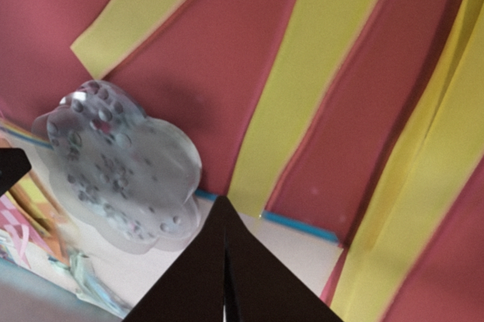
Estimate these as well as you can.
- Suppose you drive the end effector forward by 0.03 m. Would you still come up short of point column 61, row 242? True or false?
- True
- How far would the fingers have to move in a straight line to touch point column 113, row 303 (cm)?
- About 19.4 cm.
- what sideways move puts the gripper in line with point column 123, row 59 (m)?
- Close to 0.041 m left.
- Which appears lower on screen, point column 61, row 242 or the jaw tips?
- In the picture, point column 61, row 242 appears lower than the jaw tips.
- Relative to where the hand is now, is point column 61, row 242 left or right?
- Easy: left.
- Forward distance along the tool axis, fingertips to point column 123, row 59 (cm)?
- 2.5 cm ahead.
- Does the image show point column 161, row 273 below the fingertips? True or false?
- True.
